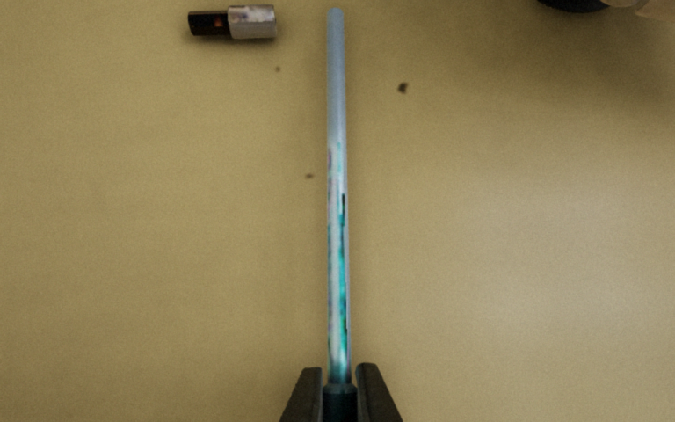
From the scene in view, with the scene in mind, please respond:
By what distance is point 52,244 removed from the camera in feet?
0.428

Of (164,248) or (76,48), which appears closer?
(164,248)

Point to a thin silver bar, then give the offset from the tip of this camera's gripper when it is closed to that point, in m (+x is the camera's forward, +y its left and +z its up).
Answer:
(338,383), offset (-0.003, 0.000, 0.001)

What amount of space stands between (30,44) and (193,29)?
0.227 ft

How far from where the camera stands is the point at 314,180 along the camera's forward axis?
5.60 inches

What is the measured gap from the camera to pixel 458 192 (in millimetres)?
144

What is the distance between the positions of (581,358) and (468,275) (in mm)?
46

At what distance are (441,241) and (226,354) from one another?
8.5 cm

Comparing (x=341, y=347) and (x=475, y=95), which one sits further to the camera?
(x=475, y=95)

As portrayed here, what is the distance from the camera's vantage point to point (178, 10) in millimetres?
162

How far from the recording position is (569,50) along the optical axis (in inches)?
6.55

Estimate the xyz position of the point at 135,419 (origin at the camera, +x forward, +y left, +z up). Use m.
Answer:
(0.116, 0.063, -0.066)

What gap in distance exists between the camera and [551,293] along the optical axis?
0.134 meters

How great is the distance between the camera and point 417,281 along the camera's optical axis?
13.3 cm

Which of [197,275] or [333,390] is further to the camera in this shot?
[197,275]

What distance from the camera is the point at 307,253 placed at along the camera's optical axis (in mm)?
134

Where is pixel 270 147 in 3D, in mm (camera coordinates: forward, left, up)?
(145, 26, 25)

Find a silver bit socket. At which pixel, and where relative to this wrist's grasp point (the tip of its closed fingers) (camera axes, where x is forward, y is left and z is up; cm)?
(254,22), offset (5.2, 3.4, 12.1)

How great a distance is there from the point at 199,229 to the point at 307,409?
0.080m
